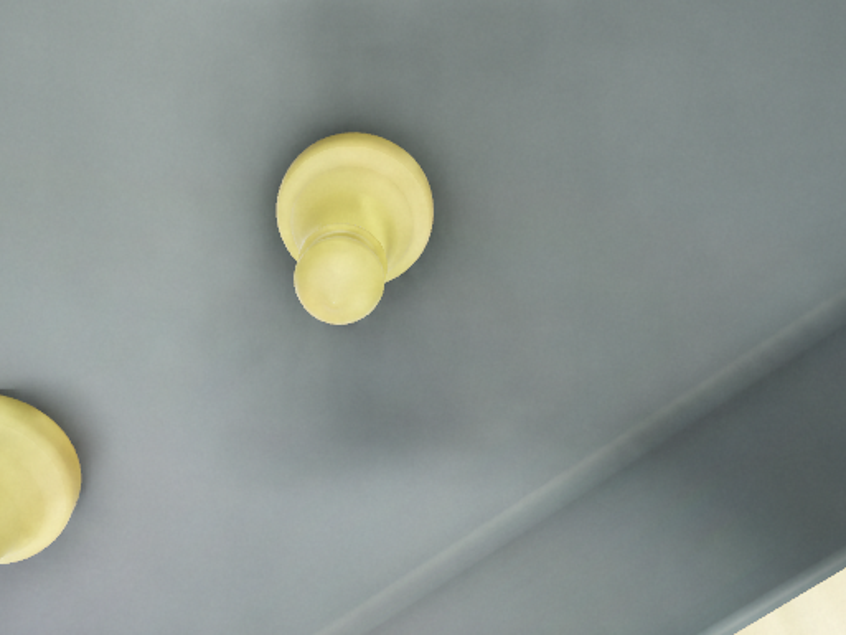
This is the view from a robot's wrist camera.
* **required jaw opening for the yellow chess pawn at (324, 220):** 2 cm.
